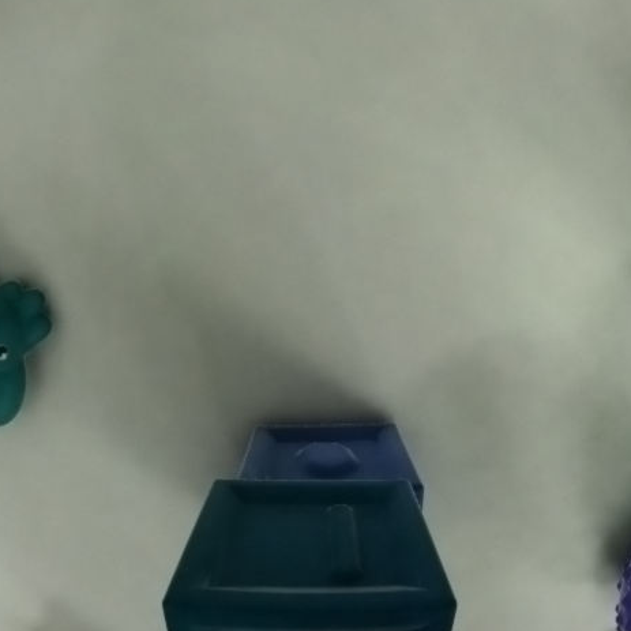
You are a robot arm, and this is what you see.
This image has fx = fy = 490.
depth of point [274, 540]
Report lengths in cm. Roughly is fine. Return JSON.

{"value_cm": 10}

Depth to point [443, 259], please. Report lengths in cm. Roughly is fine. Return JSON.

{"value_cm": 17}

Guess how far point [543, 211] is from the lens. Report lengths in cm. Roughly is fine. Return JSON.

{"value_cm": 17}

